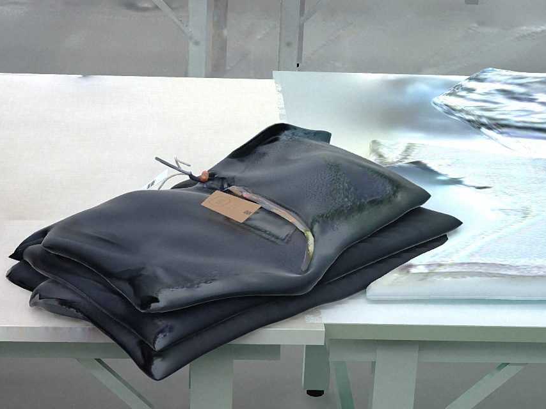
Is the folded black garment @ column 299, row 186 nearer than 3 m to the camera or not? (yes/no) Yes.
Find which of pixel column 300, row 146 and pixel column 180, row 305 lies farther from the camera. Pixel column 300, row 146.
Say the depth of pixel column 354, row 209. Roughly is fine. 2.1 m.
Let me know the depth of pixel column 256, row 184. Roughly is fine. 2.2 m.
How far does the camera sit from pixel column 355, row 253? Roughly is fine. 2.1 m.
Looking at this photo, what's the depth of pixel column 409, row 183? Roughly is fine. 2.2 m.
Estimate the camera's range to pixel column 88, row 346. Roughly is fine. 2.0 m.
